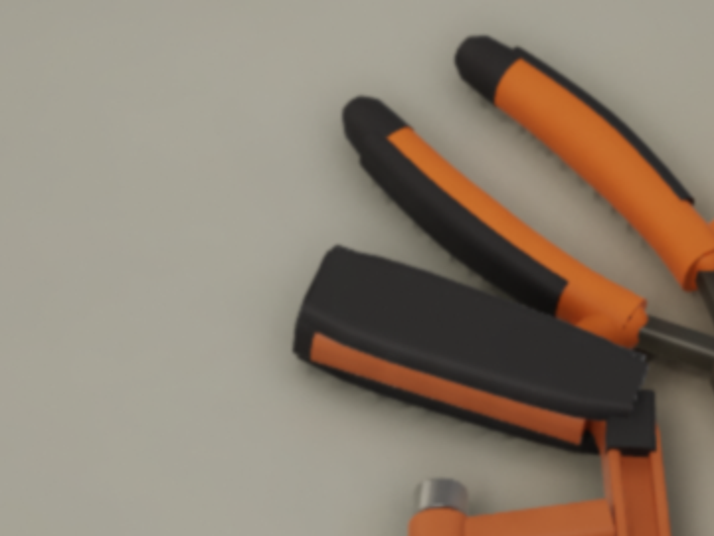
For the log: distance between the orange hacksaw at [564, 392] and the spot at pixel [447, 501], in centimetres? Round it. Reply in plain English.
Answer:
Straight line: 4 cm.
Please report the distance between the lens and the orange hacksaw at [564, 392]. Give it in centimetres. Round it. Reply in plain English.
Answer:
Approximately 82 cm.
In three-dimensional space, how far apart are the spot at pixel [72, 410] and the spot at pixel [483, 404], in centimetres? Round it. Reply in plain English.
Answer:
It's about 10 cm.
